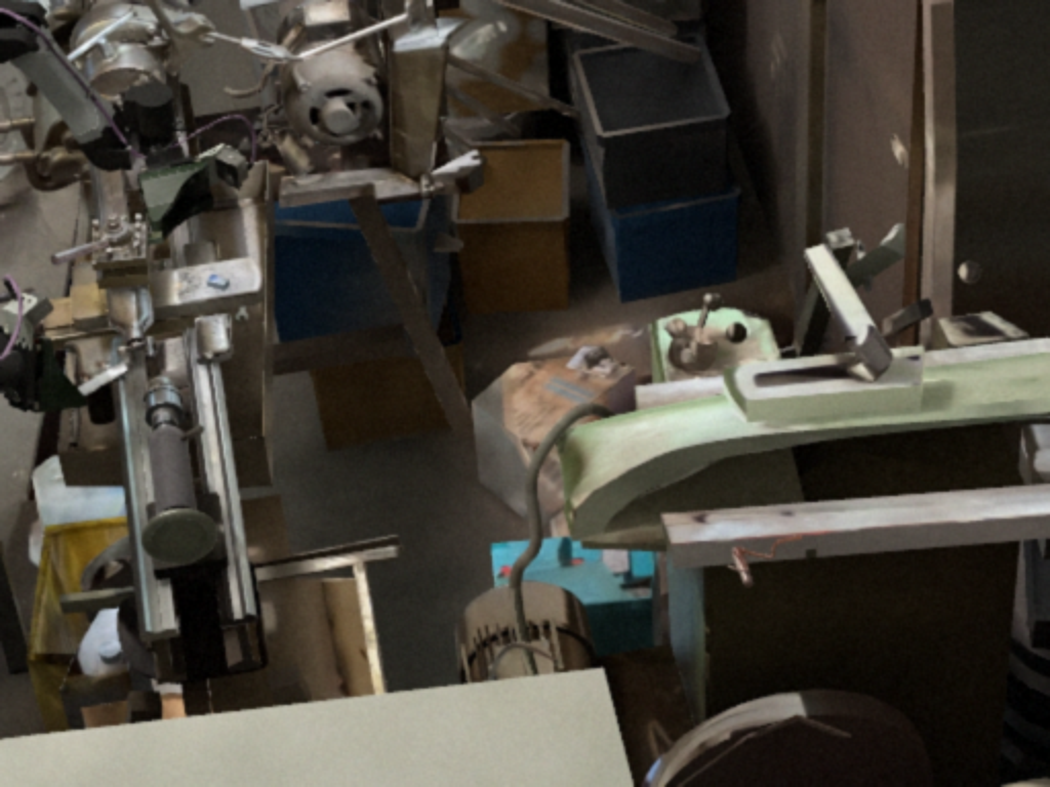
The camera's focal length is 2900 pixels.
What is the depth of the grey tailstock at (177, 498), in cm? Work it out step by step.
True size ≈ 28.0 cm
Edges: (160, 375), (188, 574)
Apparent size = √((188 − 160)² + (574 − 375)²) = 201 px
Depth = focal length × true size ÷ apparent size = 2900 × 28.0 ÷ 201 = 404.0 cm
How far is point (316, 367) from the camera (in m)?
5.263
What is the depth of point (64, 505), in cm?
516.8
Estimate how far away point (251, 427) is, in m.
4.288
